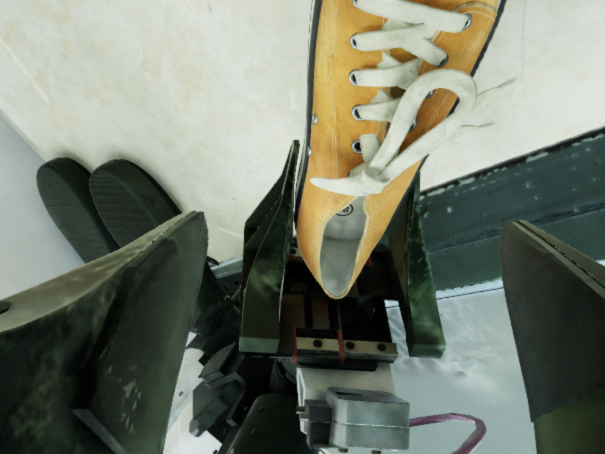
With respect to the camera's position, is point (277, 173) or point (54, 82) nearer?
point (277, 173)

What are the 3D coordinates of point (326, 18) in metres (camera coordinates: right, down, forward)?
(0.011, -0.089, 0.220)

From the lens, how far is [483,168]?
443 millimetres

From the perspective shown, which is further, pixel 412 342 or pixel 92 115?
pixel 92 115

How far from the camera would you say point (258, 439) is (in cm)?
32.7

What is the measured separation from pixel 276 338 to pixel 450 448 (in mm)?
600

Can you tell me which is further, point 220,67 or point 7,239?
point 7,239

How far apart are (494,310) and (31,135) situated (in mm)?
664

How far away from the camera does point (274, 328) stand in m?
0.288

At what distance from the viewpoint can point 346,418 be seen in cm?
25.3

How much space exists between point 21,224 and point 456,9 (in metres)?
0.782

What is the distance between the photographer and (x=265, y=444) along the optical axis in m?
0.323

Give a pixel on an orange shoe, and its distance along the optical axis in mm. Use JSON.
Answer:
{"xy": [362, 130], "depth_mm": 243}

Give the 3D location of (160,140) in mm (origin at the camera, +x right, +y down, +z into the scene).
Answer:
(-166, -102, 621)

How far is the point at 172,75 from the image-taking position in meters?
0.542

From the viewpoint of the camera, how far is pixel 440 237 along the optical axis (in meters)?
0.503

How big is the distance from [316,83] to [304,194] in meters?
0.068

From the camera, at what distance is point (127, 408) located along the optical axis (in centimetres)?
10.3
